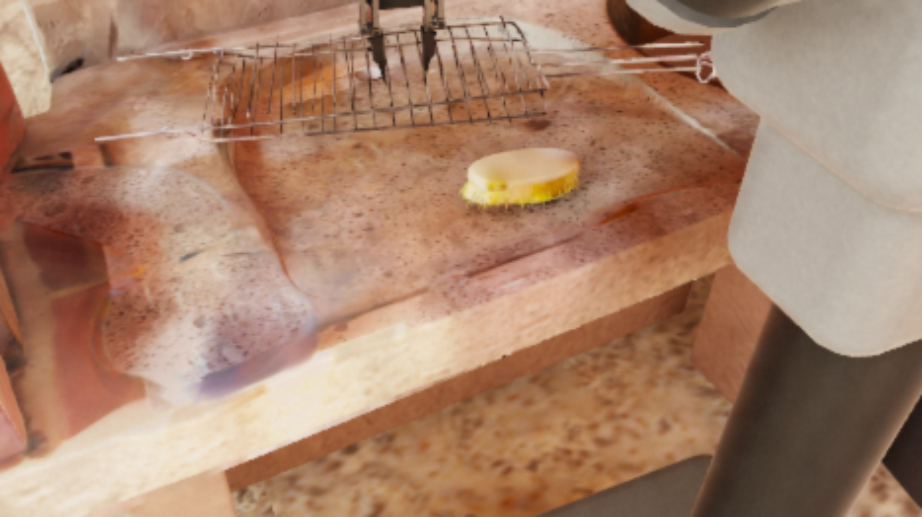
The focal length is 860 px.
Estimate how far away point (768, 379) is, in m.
0.724
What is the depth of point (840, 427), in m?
0.694
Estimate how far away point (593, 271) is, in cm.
76.6
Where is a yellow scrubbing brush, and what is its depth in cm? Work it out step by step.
Position in the image: (547, 164)
Opposite edges: (464, 186), (578, 171)
Apparent size = √((578 - 464)² + (186 - 171)²) = 115 px
Real size ≈ 11.2 cm
Distance from the camera = focal length · real size / apparent size = 860 · 11.2 / 115 = 83.8 cm
